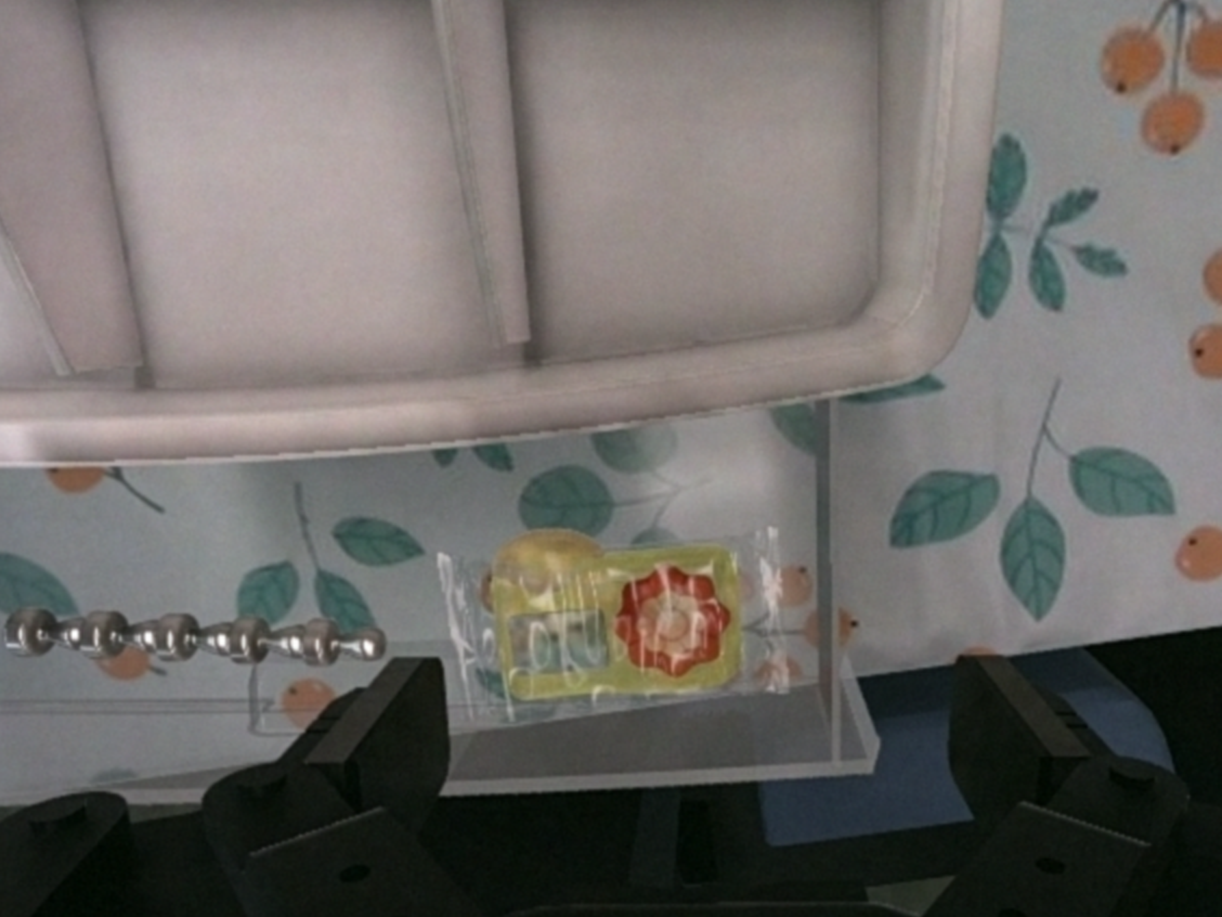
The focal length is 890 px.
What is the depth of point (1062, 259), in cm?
31.7
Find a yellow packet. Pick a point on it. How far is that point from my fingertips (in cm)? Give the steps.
Where the fingertips would meet: pixel (701, 696), depth ≈ 15.3 cm
Yellow packet: pixel (514, 618), depth ≈ 18.6 cm
Forward = object depth − fingertip depth = 18.6 − 15.3 = 3.3 cm
Right of the fingertips ≈ -4.0 cm
Down from the fingertips ≈ -1.0 cm
Straight-line distance = √(forward² + right² + down²) = √(3.3² + (-4.0)² + (-1.0)²) = 5.3 cm
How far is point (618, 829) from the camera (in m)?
0.542
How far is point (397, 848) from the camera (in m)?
0.081
